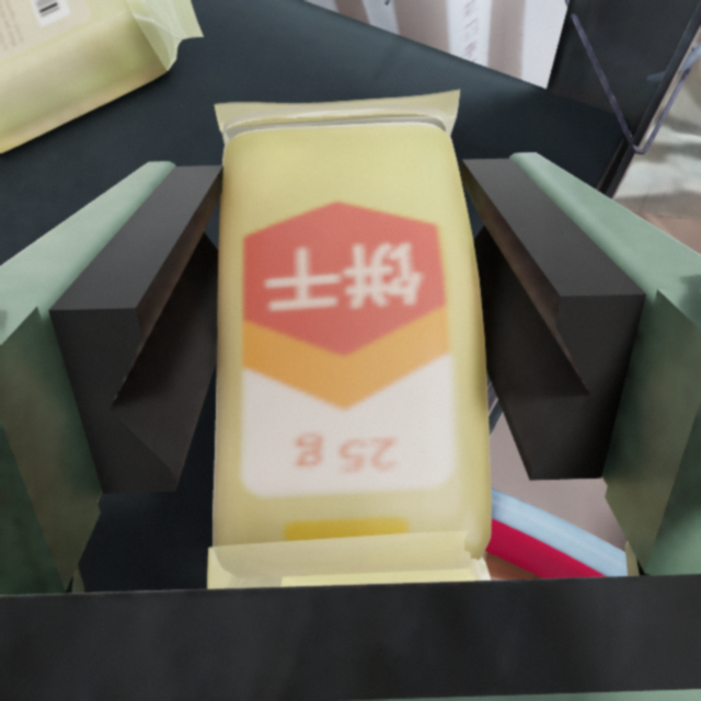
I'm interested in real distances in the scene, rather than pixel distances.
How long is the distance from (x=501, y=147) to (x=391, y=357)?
0.104 m

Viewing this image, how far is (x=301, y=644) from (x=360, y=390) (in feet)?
0.183

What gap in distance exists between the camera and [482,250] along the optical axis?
9.8 centimetres

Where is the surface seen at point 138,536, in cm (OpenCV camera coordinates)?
(-4.8, 4.2, 14.0)

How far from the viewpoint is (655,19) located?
0.445 ft

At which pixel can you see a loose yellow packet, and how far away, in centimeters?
(369, 307), 8.4 centimeters

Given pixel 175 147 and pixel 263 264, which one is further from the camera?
pixel 175 147

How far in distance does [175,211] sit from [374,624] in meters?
0.063

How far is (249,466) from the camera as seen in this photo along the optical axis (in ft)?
0.258

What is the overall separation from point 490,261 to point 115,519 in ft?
0.337

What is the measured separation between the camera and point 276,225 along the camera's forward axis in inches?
3.51

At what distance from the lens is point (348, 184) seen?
0.091 metres

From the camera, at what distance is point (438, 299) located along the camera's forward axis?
83 mm

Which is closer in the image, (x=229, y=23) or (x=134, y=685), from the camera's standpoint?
(x=134, y=685)

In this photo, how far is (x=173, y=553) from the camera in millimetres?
138

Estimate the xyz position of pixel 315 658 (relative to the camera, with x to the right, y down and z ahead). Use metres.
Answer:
(-0.001, 0.012, 0.024)

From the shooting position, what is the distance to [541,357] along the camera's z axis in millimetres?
70

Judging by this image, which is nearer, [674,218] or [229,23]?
[229,23]
